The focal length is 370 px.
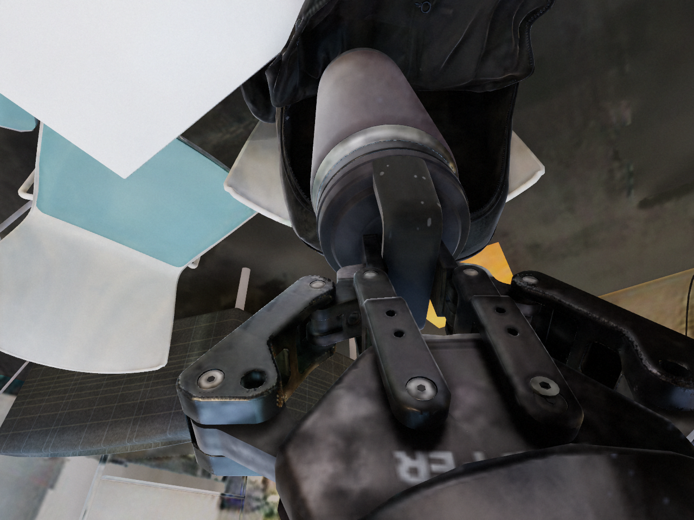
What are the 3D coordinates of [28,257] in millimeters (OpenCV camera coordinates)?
(-774, -7, 902)

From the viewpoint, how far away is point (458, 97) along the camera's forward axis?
0.563 metres

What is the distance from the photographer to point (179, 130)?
0.501 metres

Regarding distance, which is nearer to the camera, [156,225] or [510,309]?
[510,309]

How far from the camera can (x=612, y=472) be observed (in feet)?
0.127

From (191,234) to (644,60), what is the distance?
4.831 ft

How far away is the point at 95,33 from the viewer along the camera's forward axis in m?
0.409

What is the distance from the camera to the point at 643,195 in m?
1.586

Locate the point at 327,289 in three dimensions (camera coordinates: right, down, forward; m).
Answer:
(-0.006, 0.009, 0.119)

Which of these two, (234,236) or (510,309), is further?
(234,236)

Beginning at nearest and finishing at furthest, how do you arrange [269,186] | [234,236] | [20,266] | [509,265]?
[269,186]
[20,266]
[234,236]
[509,265]

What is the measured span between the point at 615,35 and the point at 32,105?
56.07 inches

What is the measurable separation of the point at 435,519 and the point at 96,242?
3.976 feet

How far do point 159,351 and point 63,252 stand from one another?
0.358 m

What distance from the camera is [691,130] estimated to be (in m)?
1.351

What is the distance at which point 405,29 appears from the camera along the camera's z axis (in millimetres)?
385

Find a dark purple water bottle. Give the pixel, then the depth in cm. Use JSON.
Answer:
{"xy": [357, 120], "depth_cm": 19.4}

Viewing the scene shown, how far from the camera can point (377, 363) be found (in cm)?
8.8
